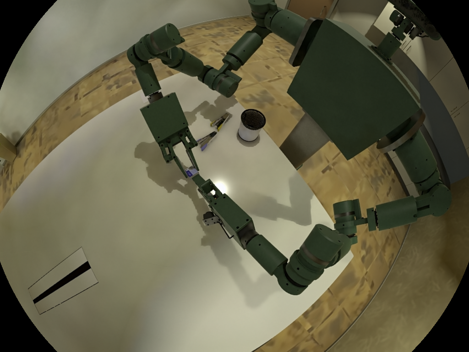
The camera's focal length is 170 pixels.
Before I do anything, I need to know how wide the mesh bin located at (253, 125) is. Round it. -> ~8 cm
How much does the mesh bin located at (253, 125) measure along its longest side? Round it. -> ~13 cm
